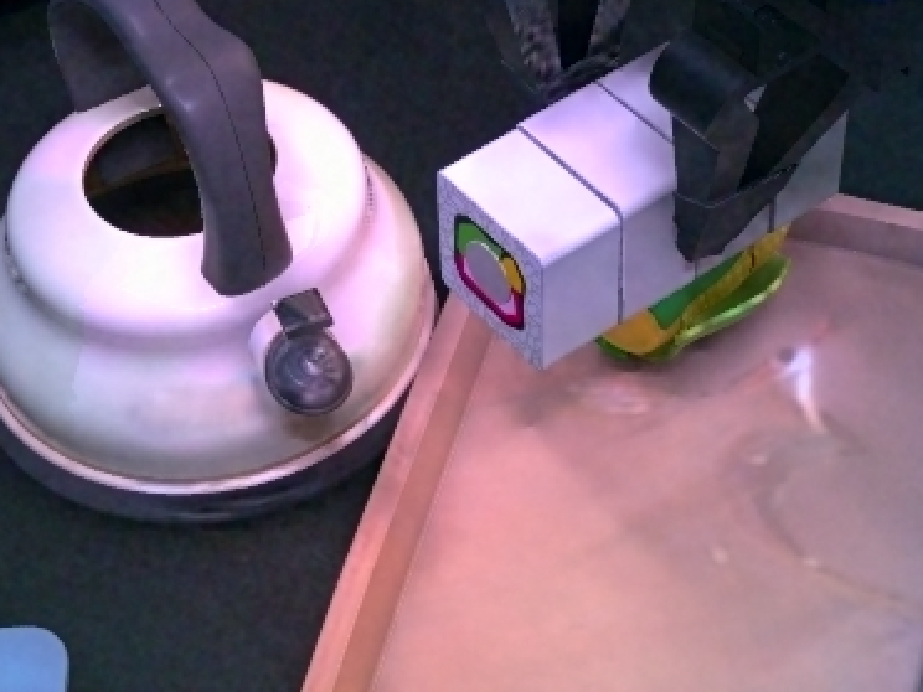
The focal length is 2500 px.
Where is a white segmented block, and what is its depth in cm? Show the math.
Pixel: (626, 140)
Endpoints: (573, 94), (674, 290)
Span in the image = √((674 - 573)² + (290 - 94)²) = 220 px
Real span ≈ 5.0 cm
Depth = focal length × real span / span in the image = 2500 × 5.0 / 220 = 56.8 cm
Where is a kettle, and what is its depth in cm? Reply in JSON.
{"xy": [184, 269], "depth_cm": 61.8}
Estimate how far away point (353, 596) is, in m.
0.605
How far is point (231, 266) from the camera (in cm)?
60.4
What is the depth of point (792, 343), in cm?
66.6
